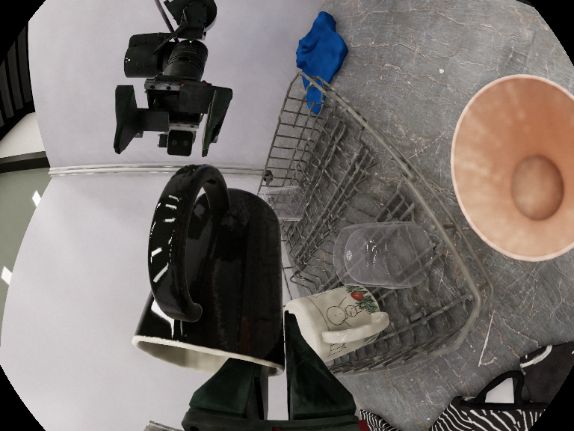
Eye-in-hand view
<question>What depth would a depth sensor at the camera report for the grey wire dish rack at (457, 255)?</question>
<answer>0.118 m</answer>
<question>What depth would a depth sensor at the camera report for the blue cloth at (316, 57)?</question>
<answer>0.426 m</answer>
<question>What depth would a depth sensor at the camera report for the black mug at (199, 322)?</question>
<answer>0.078 m</answer>
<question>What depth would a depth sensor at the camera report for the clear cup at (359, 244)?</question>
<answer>0.205 m</answer>
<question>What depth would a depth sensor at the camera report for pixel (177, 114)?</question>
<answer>0.268 m</answer>
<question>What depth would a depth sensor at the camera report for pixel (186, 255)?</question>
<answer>0.105 m</answer>
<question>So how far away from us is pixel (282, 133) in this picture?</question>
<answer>0.670 m</answer>
